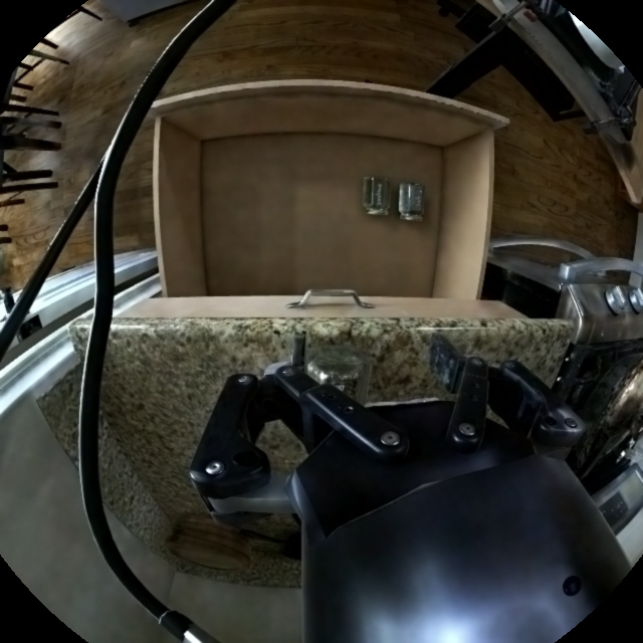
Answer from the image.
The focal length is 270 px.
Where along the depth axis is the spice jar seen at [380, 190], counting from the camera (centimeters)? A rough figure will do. about 56cm
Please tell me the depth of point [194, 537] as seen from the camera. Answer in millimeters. about 378mm
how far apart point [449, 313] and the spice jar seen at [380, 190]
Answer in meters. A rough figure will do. about 0.35m
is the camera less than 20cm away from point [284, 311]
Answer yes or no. no
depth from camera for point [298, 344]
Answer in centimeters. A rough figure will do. about 15cm
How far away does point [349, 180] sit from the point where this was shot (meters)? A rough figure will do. about 0.60m
